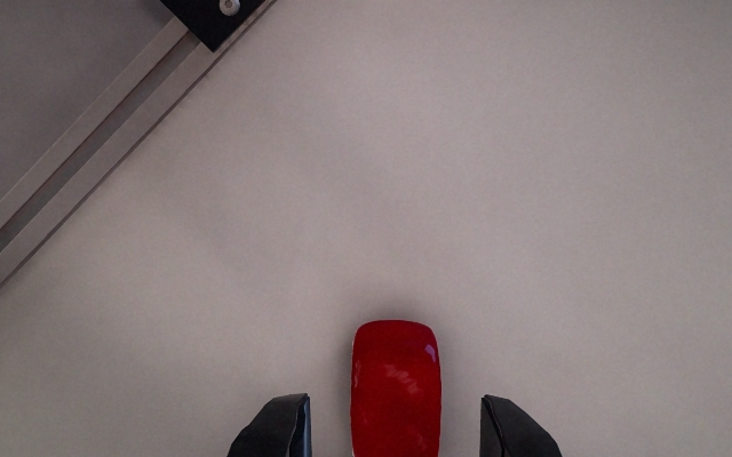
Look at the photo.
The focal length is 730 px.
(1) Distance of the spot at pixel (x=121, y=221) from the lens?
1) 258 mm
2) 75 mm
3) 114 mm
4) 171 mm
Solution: 1
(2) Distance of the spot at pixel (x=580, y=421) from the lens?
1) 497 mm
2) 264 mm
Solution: 2
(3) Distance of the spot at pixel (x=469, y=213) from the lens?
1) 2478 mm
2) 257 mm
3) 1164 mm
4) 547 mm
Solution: 2
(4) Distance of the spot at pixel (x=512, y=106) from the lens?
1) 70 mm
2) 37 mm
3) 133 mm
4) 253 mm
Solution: 4
